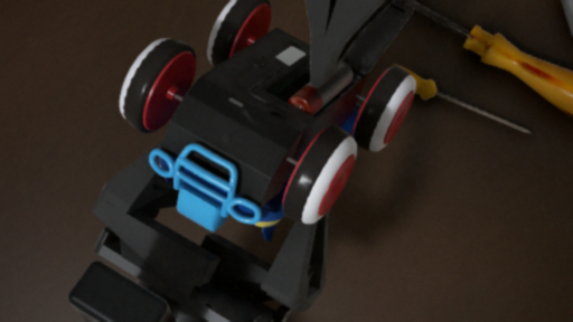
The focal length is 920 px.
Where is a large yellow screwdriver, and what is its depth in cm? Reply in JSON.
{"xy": [561, 96], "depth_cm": 65.0}
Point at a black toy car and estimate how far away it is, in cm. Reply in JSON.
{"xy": [208, 140], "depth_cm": 43.4}
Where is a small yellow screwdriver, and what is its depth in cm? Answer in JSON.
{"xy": [429, 92], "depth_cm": 66.9}
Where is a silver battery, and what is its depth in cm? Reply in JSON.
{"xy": [321, 96], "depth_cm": 45.9}
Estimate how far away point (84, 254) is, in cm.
68.6
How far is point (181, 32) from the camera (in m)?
0.711
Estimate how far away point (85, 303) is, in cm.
40.5
